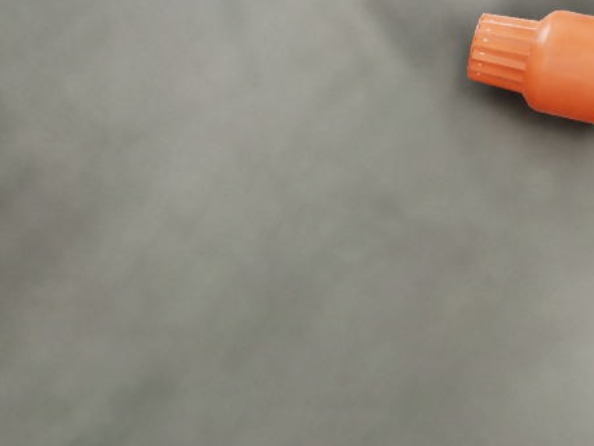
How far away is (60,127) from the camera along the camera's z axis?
0.180 m

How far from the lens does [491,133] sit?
15.0cm

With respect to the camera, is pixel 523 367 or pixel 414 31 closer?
pixel 523 367

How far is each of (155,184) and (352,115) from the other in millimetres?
47

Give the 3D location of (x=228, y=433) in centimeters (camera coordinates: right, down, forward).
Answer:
(-1.3, 4.2, 15.2)

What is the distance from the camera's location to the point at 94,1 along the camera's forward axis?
186 mm

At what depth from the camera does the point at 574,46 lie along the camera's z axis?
129mm

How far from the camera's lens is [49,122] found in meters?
0.181

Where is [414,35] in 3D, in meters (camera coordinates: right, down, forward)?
(0.026, -0.041, 0.160)

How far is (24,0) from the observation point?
0.629 ft

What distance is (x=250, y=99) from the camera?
16.8 centimetres

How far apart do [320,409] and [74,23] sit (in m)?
0.111

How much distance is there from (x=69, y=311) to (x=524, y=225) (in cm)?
9.9

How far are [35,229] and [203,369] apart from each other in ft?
0.173

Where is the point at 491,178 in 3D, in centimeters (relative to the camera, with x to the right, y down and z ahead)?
(4.0, -0.9, 14.8)

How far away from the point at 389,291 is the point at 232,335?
0.034 m

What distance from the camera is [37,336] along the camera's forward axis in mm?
169

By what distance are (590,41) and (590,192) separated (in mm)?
30

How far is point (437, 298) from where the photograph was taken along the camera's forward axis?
14.6cm
